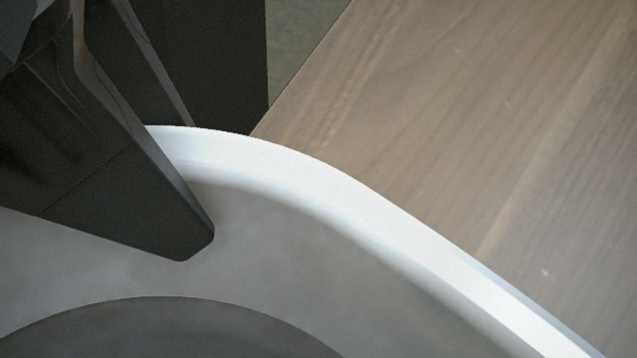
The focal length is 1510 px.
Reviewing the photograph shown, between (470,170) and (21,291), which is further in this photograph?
(470,170)

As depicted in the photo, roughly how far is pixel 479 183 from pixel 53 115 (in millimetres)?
327

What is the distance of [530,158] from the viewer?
619mm

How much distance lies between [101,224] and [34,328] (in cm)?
4.3

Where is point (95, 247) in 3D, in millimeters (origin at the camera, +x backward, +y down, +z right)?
(-343, 15, -51)

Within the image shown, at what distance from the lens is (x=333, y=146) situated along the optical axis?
2.046ft

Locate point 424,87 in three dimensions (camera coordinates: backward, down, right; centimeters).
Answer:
(-64.5, -3.9, 4.5)

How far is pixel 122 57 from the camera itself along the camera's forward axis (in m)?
0.343

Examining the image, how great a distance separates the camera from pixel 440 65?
654 millimetres

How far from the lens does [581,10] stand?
0.676m

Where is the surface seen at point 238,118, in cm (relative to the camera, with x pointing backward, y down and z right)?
(-124.9, -5.0, -6.6)

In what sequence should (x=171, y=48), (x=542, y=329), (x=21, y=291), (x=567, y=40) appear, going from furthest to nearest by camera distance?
(x=171, y=48) > (x=567, y=40) > (x=21, y=291) > (x=542, y=329)

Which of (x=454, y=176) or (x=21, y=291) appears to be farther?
(x=454, y=176)

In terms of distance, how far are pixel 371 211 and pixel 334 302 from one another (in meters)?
0.026

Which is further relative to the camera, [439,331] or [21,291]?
[21,291]

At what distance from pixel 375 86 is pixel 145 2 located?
0.437 metres

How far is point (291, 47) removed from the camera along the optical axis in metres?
1.891

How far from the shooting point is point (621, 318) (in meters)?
0.568

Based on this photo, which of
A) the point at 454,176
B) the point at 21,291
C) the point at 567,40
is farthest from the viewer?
the point at 567,40

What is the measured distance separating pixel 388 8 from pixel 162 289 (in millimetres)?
346

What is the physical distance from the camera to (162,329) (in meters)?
0.361

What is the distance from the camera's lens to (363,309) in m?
0.329
